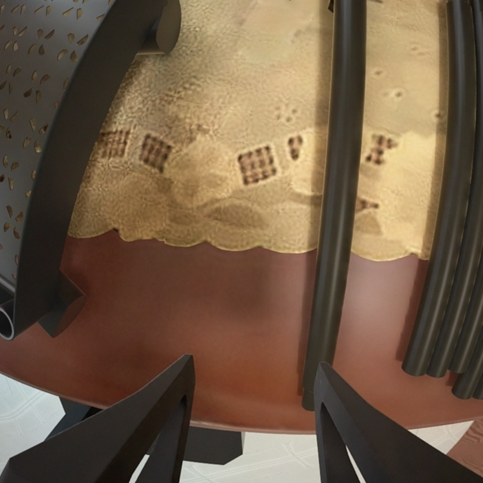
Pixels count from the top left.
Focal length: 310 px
Query: How much should the end effector move right or left, up or down, and forward or back to get to the black tray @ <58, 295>? Report lengths in centimeters. Roughly is fine.
Result: left by 11, up by 1, forward by 4
Query: How much should the end effector move right or left, up or down, and forward or back to get to the black leg @ <331, 256>? Report lengths in centimeters. Roughly is fine.
Result: right by 3, up by 2, forward by 5
Query: How much should the end effector move right or left, up or down, and forward or back to get to the spot at <50, 295>? Report lengths in centimeters. Roughly is fine.
Result: left by 11, up by 1, forward by 4
Query: How much should the end effector move right or left, up or down, and forward or back to get to the spot at <478, 82>? Report lengths in centimeters. Roughly is fine.
Result: right by 12, up by 12, forward by 7
